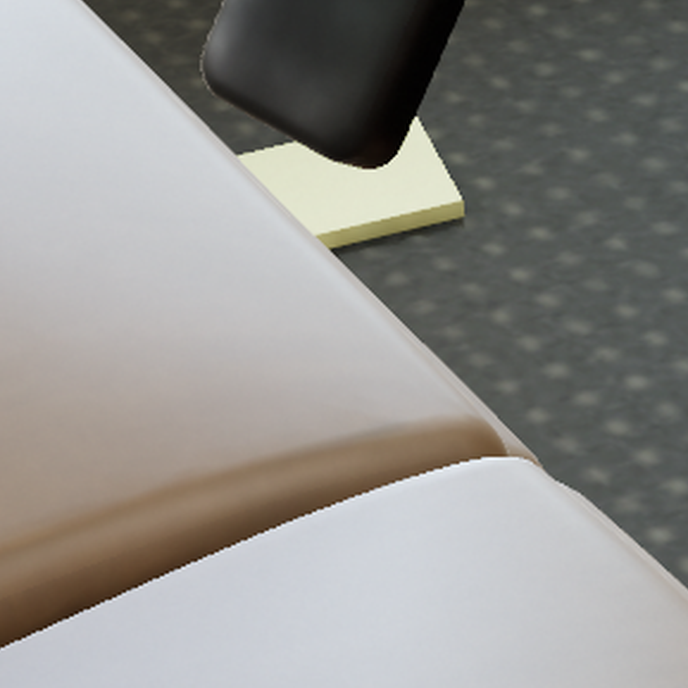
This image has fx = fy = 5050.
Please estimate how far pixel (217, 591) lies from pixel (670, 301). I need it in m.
0.98 m
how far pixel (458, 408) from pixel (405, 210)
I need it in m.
0.94 m
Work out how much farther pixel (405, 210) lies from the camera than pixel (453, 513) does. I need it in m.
0.99 m
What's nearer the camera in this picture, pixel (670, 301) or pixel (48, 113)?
pixel (48, 113)
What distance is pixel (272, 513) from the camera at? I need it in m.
1.42 m
